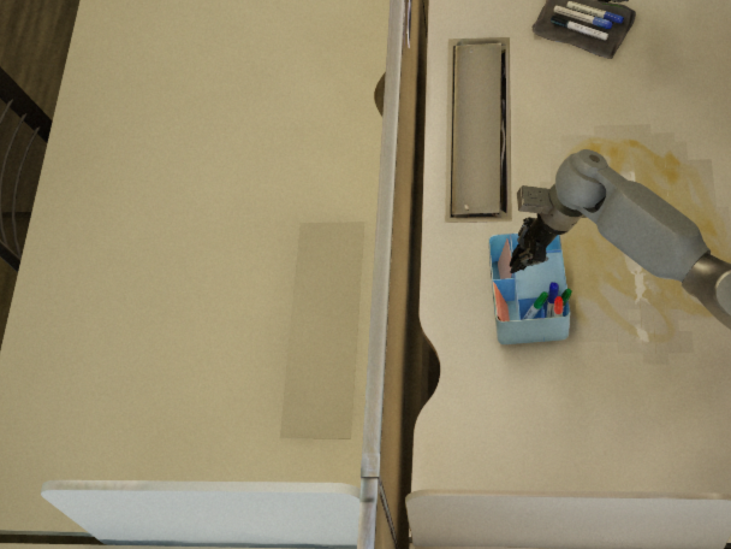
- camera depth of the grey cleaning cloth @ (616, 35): 2.77 m
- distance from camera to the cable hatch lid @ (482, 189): 2.61 m
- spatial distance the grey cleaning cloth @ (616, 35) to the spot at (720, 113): 0.31 m
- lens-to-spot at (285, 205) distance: 2.67 m
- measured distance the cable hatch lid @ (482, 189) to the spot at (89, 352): 0.89 m
